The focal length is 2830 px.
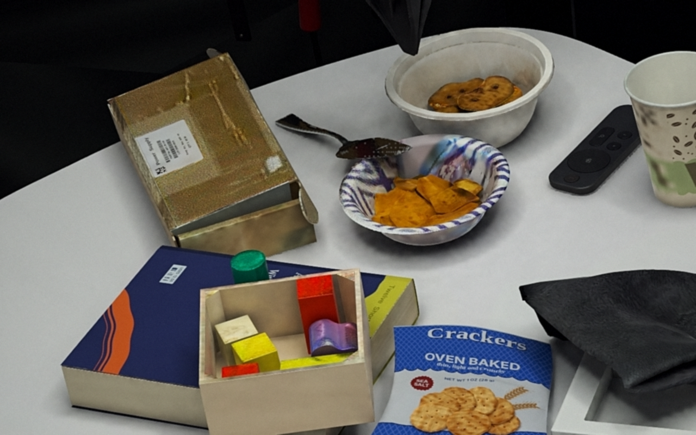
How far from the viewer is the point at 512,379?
2.258m

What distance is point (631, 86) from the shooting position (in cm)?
244.4

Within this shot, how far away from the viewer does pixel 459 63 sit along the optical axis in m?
2.652

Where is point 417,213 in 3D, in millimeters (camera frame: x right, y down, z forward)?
(61, -3, 2494)

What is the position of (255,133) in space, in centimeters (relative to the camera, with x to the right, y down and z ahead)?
(-8.3, -7.6, 255.0)

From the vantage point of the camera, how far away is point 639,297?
2268 millimetres

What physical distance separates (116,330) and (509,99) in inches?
18.44

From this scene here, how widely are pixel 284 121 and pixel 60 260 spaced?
0.877 feet

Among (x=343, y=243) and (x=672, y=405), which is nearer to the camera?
(x=672, y=405)

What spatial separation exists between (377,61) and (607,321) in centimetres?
59.6

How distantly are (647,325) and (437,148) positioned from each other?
0.382m

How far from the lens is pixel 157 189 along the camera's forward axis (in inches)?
99.28

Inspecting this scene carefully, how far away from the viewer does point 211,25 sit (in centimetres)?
439.2

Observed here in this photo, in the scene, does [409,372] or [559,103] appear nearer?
[409,372]

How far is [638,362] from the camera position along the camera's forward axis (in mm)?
2174

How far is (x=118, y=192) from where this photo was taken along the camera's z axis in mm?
2625

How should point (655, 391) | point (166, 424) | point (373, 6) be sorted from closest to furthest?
point (655, 391)
point (166, 424)
point (373, 6)
